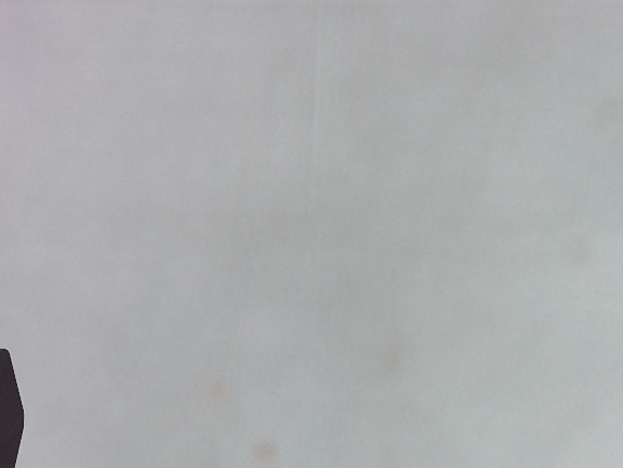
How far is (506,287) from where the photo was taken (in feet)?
0.808

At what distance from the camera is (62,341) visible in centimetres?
25.9

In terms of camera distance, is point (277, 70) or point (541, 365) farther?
point (541, 365)

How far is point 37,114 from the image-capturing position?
220 millimetres

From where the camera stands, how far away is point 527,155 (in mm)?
224

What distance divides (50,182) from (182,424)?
94mm

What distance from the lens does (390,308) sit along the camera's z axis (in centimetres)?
25.1

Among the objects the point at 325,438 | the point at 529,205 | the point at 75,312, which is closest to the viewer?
the point at 529,205

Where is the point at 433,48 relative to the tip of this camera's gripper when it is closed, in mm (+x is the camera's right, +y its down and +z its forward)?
(27, -68, 90)

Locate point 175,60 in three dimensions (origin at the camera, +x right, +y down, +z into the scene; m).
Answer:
(-0.034, -0.044, 0.211)

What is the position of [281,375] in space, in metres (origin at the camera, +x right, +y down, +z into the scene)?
(-0.009, 0.045, 0.265)

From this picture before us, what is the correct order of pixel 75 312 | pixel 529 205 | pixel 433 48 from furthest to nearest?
pixel 75 312 → pixel 529 205 → pixel 433 48

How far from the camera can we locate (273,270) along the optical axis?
244 millimetres

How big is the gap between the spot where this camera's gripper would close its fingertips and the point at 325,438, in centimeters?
16.7

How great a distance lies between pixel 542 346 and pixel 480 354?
1.9cm

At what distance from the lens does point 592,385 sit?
266mm

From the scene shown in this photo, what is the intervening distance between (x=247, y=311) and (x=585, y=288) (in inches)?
3.96

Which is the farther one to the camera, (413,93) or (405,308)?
(405,308)

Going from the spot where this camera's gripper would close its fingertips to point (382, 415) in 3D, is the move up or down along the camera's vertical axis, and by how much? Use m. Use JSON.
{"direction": "down", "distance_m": 0.038}

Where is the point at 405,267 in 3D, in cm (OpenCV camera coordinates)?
(2.7, 1.0, 24.3)

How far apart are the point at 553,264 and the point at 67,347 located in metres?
0.149

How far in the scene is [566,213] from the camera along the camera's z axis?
0.764ft

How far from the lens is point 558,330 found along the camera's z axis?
254 mm

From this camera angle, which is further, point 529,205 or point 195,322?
point 195,322

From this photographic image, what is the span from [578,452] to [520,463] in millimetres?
19

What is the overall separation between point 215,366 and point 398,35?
0.119m

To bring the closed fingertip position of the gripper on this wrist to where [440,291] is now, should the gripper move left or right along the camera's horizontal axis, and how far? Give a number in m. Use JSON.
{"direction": "right", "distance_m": 0.035}
